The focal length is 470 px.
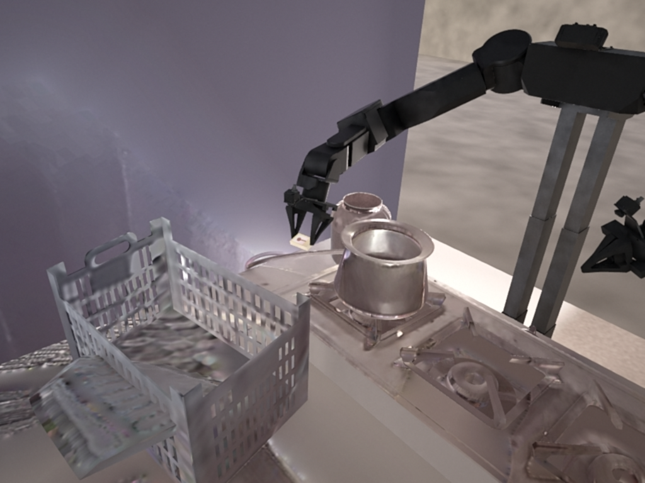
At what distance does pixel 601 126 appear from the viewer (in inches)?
45.72

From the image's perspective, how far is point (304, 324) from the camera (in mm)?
784

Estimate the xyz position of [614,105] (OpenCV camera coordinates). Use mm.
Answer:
(623, -290, 1014)

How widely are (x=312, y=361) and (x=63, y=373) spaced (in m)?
0.401

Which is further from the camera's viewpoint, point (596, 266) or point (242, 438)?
point (596, 266)

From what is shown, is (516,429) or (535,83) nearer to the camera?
(516,429)

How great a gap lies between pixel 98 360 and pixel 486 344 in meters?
0.686

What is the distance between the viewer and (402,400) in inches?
27.79

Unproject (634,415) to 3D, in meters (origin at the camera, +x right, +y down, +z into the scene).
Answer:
(0.465, 0.259, 0.707)

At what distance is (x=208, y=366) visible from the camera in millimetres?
939

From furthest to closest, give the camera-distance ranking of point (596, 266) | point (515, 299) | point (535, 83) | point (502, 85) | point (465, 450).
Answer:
1. point (515, 299)
2. point (502, 85)
3. point (535, 83)
4. point (596, 266)
5. point (465, 450)

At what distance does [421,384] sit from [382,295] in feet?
0.507

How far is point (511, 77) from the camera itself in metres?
1.173

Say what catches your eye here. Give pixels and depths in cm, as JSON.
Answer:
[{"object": "steel pot", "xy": [387, 269], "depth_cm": 78.7}, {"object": "gas hose", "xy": [256, 263], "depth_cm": 125.2}, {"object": "grey plastic crate", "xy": [109, 394], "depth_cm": 68.0}]

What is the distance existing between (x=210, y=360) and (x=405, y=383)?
41.4cm

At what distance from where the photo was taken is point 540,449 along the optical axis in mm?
623

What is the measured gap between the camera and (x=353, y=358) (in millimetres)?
777

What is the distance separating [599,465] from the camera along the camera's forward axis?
0.639 m
